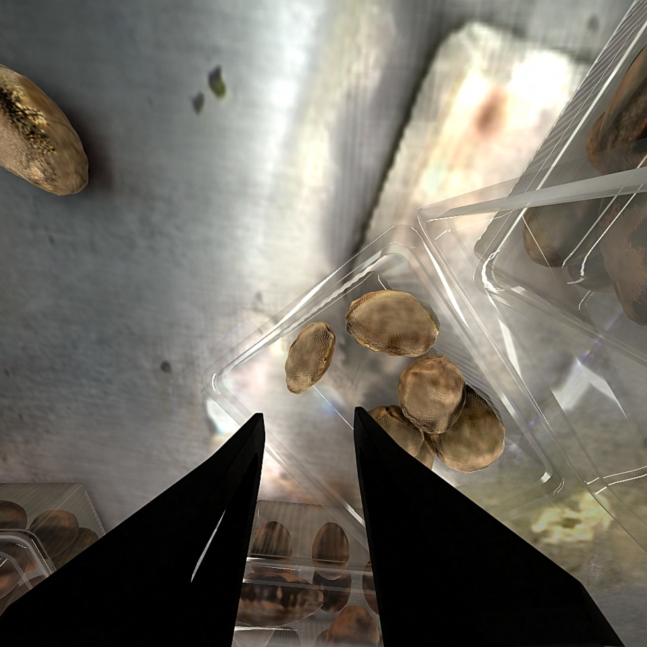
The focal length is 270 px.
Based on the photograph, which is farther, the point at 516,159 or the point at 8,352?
the point at 8,352

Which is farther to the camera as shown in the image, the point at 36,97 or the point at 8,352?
the point at 8,352

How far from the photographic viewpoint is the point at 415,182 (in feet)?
0.472

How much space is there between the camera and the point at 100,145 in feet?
0.476

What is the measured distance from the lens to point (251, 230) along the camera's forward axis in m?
0.155

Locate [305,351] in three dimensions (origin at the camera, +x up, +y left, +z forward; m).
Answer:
(-0.015, 0.010, 0.141)

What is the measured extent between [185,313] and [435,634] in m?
0.178

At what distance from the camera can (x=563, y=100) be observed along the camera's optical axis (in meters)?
0.130

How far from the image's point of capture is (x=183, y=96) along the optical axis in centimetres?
13.6

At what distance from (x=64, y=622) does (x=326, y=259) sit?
0.492ft

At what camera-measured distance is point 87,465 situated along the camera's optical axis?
219 millimetres

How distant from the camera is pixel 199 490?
0.061m

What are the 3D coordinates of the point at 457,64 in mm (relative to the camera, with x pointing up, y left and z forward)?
(122, -63, 128)

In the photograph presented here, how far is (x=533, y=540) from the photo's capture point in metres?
0.224

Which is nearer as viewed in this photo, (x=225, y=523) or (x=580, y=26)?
(x=225, y=523)

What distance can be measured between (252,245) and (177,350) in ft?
0.292

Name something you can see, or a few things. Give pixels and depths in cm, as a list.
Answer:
- root vegetable [312, 361]: 14.2 cm

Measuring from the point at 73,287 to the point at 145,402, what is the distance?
0.293 ft
